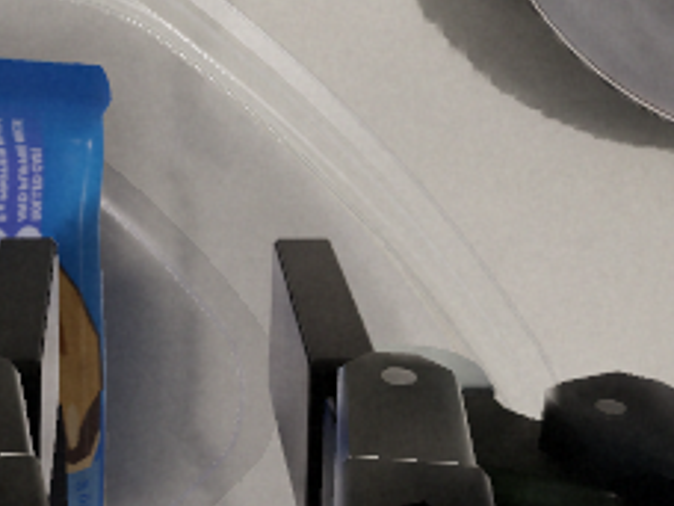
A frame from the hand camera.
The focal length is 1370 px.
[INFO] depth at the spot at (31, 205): 24 centimeters.
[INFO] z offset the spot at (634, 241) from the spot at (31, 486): 17 centimeters.
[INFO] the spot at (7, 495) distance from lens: 10 centimeters.
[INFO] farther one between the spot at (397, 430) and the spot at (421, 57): The spot at (421, 57).
